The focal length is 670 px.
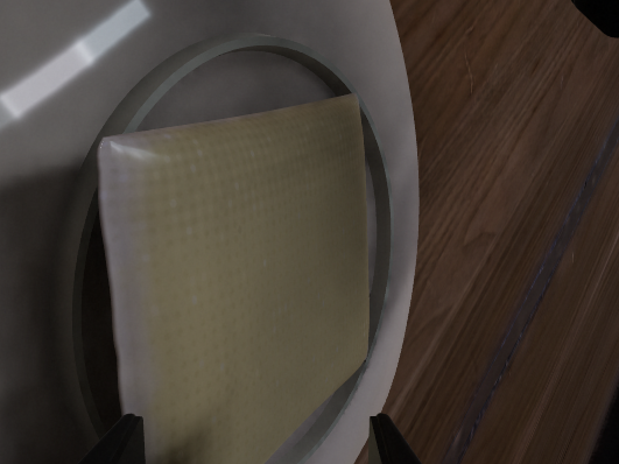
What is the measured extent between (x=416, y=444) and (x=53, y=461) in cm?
21.9

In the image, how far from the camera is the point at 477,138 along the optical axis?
331mm

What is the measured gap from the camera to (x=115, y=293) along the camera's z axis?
0.346 ft

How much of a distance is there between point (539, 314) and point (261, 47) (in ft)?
1.109

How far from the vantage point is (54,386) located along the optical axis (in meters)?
0.132

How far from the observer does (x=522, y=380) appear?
1.419 feet

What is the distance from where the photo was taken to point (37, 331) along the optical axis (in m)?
0.128

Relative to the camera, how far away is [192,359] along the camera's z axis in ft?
0.383

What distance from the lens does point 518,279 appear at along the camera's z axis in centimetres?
40.2

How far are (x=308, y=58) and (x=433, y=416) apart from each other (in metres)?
0.215

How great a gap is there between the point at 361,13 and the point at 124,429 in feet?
0.517

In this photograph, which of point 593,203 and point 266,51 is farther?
point 593,203

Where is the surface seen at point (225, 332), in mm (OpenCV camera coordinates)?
(-15, 19, 123)

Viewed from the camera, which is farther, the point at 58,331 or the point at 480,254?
the point at 480,254

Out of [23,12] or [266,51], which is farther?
[266,51]

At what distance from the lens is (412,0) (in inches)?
10.48

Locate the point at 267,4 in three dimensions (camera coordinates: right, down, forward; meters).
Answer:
(-0.011, -0.057, 0.169)
